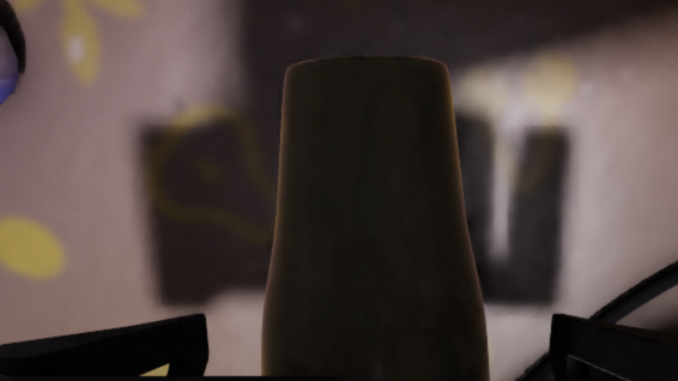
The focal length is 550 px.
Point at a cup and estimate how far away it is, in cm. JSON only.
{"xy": [407, 267], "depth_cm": 14.7}
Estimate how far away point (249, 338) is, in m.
0.218
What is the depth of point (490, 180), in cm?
20.2
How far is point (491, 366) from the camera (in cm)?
22.1
